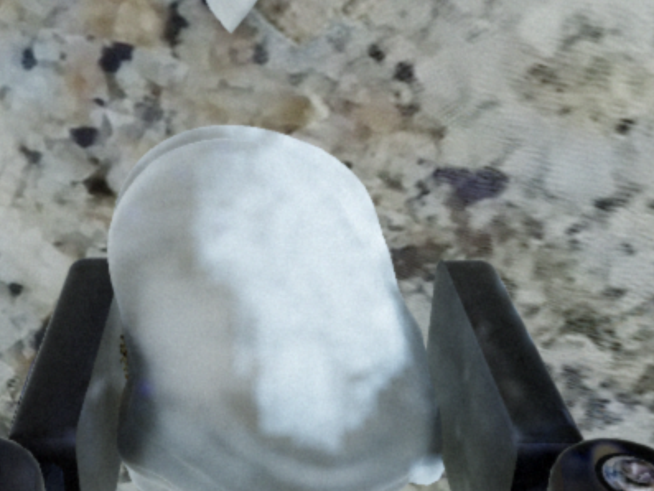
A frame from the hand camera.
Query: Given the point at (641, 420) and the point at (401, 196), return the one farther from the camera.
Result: The point at (641, 420)
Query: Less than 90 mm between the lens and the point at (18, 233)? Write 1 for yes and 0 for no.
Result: 0
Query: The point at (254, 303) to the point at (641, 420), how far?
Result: 177 mm
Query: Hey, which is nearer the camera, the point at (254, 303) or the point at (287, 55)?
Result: The point at (254, 303)
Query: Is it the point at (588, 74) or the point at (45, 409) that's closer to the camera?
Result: The point at (45, 409)
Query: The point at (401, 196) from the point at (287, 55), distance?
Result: 42 mm
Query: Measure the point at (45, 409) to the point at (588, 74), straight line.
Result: 144 mm
